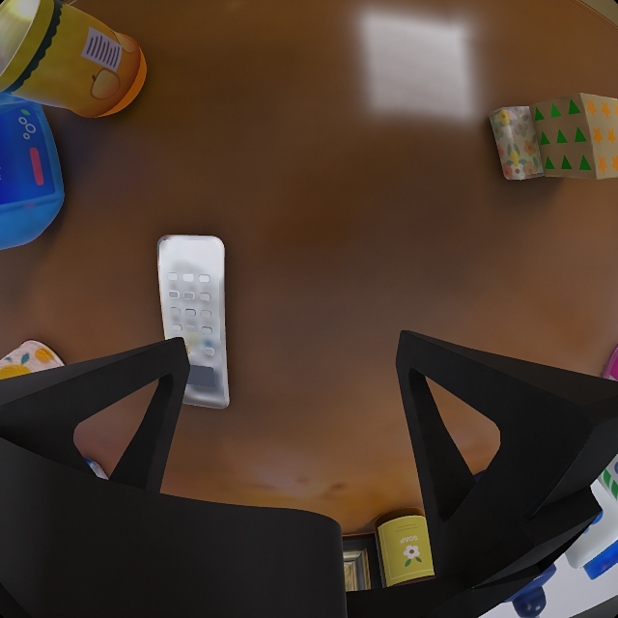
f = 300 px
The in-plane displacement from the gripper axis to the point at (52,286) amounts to 9.4 in to the left and 0.5 in down.
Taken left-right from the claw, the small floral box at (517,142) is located 6.0 in to the right.
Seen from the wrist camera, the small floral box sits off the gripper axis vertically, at 3.8 in up.
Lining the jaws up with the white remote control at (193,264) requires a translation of 2.8 in to the left and 0.1 in up.
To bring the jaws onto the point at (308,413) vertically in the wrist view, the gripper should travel 5.4 in down.
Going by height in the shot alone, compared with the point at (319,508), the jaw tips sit higher.
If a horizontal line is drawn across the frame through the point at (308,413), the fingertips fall above it.
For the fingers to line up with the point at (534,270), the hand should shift 7.9 in to the right.
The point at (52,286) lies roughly 10.4 in from the fingertips.
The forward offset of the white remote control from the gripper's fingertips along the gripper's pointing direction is 3.8 in.
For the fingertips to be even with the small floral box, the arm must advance 3.9 in.
